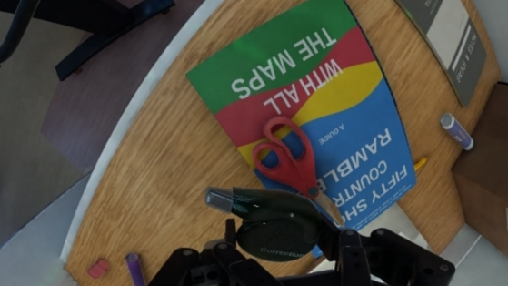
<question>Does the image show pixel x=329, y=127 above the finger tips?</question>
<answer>Yes.</answer>
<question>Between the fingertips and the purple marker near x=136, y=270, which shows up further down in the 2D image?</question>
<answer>The purple marker near x=136, y=270.</answer>
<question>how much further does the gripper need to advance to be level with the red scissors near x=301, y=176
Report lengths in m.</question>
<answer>About 0.028 metres.</answer>
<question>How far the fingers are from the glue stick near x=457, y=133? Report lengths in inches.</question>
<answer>About 11.6 inches.</answer>
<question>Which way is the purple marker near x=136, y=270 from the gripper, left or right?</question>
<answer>Left.</answer>
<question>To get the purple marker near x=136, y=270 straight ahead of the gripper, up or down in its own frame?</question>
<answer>Down.</answer>
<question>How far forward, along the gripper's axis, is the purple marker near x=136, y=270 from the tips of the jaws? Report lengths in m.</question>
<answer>About 0.083 metres.</answer>
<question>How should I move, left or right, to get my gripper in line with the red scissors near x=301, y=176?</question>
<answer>Right.</answer>
